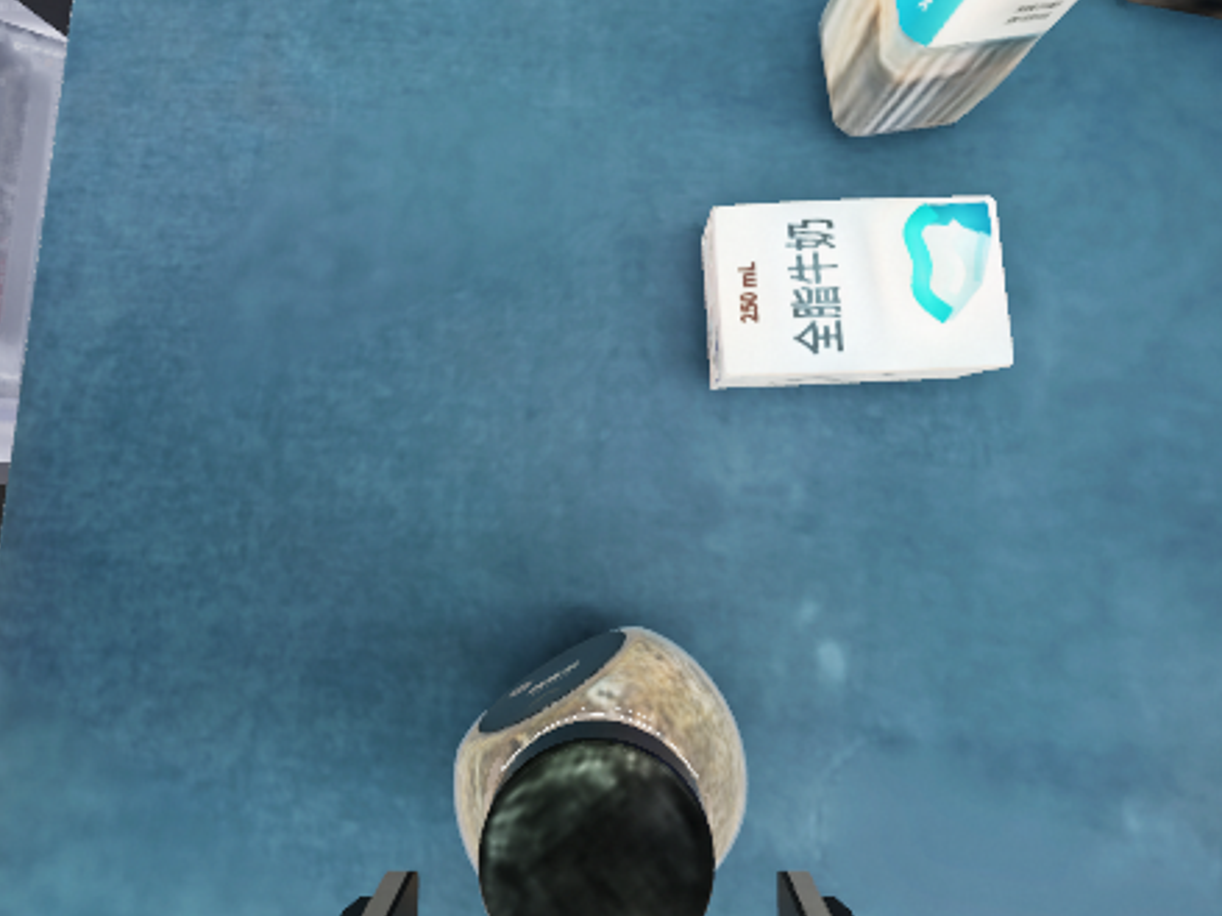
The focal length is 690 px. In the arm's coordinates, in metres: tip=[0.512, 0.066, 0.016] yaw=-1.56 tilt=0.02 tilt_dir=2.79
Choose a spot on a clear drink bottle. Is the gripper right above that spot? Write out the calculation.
Clear drink bottle: pixel (919, 9)
Going straight down, the gripper lands at: (599, 866)
Gap right in the image ≈ 0.100 m
Gap up in the image ≈ 0.247 m
Image right, in the arm's axes = (cos(yaw), sin(yaw)) = (cos(-1.56), sin(-1.56)) = (0.011, -1.000)
Image up, in the arm's axes = (-sin(yaw), cos(yaw)) = (1.000, 0.011)
Move = gap right * image right + gap up * image up = 0.100 * (0.011, -1.000) + 0.247 * (1.000, 0.011) = (0.248, -0.097) m
Goal = tip + move = (0.512, 0.066) + (0.248, -0.097) = (0.760, -0.031) m
Distance to move = sqrt(0.248^2 + (-0.097)^2) = 0.266 m
Lined up (within 0.02 m)? 0.266 >= 0.02, so no
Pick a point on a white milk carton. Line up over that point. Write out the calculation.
White milk carton: pixel (839, 302)
Going straight down, the gripper lands at: (599, 866)
Gap right in the image ≈ 0.085 m
Gap up in the image ≈ 0.163 m
Image right, in the arm's axes = (cos(yaw), sin(yaw)) = (cos(-1.56), sin(-1.56)) = (0.011, -1.000)
Image up, in the arm's axes = (-sin(yaw), cos(yaw)) = (1.000, 0.011)
Move = gap right * image right + gap up * image up = 0.085 * (0.011, -1.000) + 0.163 * (1.000, 0.011) = (0.164, -0.083) m
Goal = tip + move = (0.512, 0.066) + (0.164, -0.083) = (0.676, -0.017) m
Distance to move = sqrt(0.164^2 + (-0.083)^2) = 0.184 m
Lined up before the move (within 0.02 m)? 0.184 >= 0.02, so no
